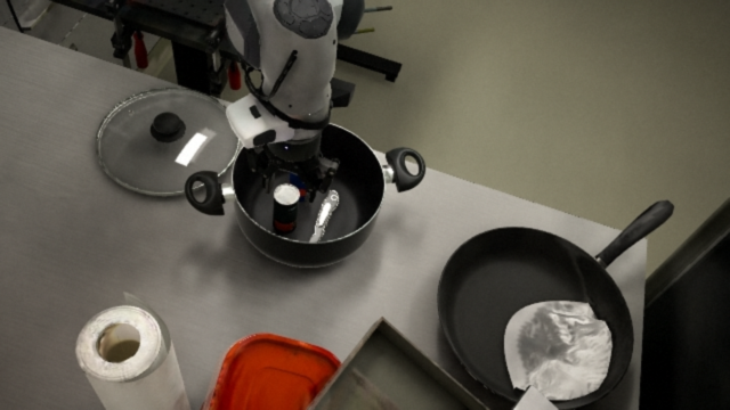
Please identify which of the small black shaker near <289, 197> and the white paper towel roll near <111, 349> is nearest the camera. the white paper towel roll
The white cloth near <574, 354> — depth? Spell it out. one thousand twenty-eight millimetres
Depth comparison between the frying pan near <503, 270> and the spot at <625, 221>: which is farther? the spot at <625, 221>
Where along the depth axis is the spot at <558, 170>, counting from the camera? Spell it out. two thousand five hundred two millimetres
